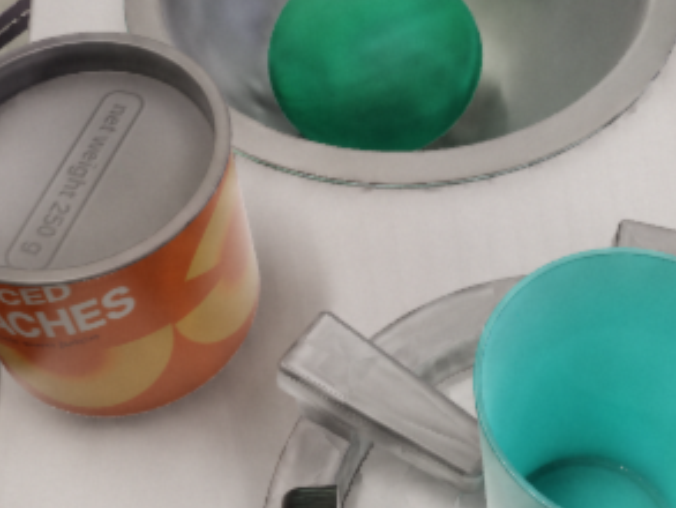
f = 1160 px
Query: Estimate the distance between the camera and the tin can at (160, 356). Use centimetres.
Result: 24.8
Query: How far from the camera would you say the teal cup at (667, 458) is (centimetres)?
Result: 22.1
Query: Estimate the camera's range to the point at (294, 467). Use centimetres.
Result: 24.3
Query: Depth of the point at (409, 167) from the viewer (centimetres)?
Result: 29.5
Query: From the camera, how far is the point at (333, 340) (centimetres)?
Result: 24.2
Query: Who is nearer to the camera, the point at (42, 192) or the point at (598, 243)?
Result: point at (42, 192)
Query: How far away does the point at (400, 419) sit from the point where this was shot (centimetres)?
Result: 23.2
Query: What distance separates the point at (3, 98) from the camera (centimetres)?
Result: 25.5
